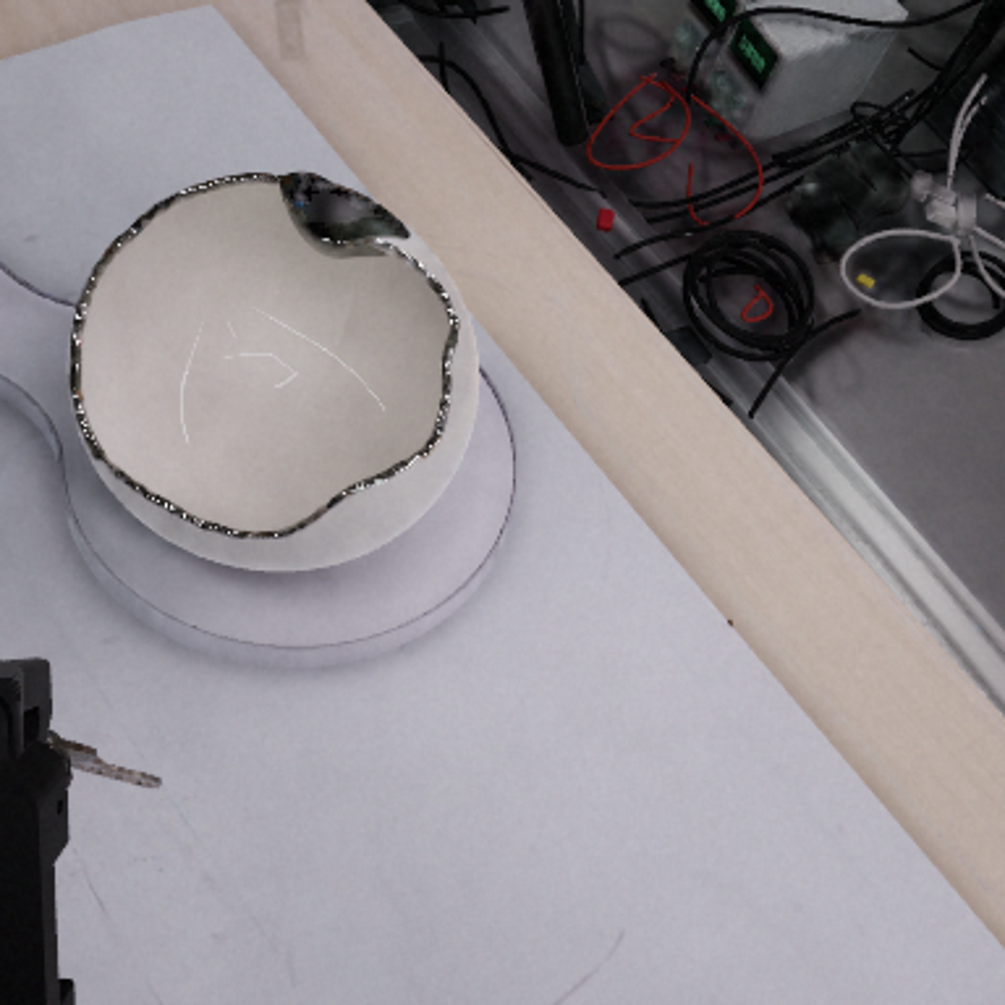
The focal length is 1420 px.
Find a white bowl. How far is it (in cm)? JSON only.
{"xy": [221, 312], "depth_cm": 53.0}
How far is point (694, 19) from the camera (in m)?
1.56
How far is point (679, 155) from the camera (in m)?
1.55
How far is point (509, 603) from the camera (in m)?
0.54
